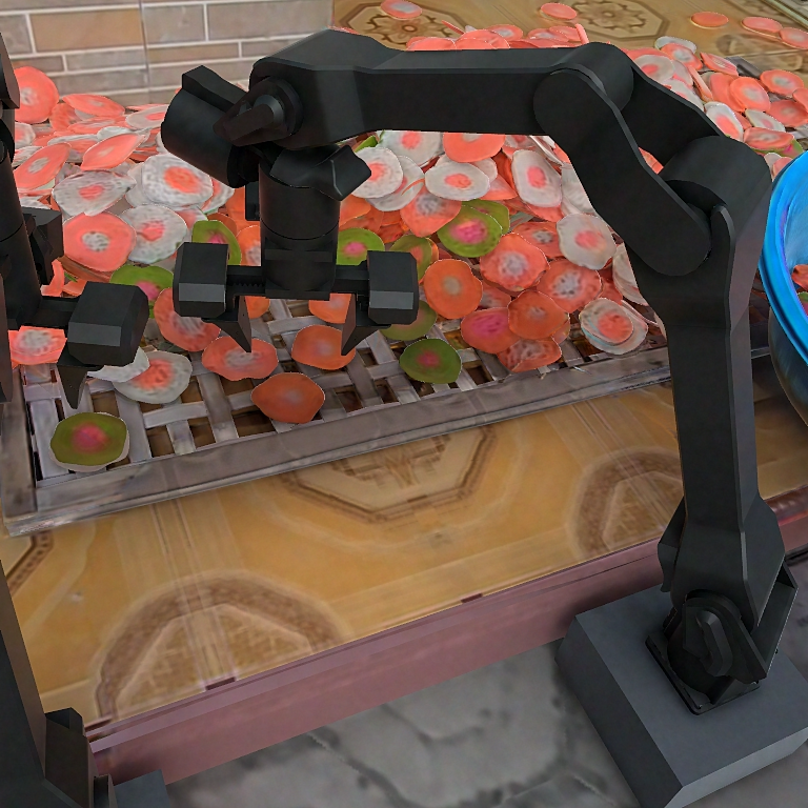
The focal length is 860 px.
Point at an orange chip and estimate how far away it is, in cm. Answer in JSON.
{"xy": [303, 400], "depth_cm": 77.3}
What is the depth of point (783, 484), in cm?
79.0
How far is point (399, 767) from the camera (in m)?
0.646
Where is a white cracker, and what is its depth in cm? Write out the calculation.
Pixel: (167, 227)
Opposite edges: (135, 236), (186, 225)
Size in pixels = sqrt((186 - 135)^2 + (236 - 225)^2) = 52 px
Actual size: about 4.8 cm
Depth = focal length * actual size / size in pixels = 860 * 4.8 / 52 = 79.4 cm
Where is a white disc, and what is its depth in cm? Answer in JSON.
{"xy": [599, 243], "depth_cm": 90.0}
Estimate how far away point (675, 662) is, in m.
0.631
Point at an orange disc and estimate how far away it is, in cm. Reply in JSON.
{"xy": [510, 257], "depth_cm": 88.9}
